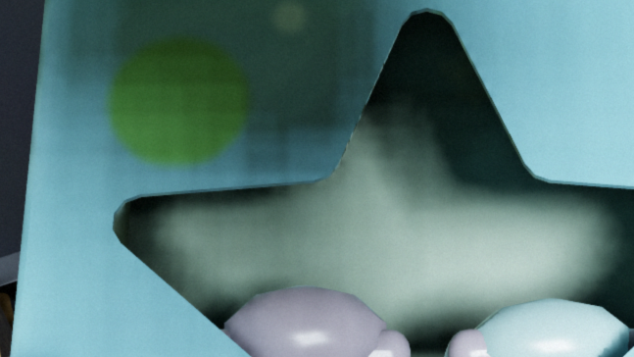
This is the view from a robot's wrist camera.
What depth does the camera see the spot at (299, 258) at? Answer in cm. Around 10 centimeters.
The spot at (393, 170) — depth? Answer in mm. About 104 millimeters from the camera.
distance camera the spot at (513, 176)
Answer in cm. 10 centimeters, roughly.
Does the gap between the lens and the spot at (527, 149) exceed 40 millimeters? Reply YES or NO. YES.
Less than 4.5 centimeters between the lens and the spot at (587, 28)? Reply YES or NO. NO.
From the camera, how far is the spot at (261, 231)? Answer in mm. Estimated at 102 millimeters.
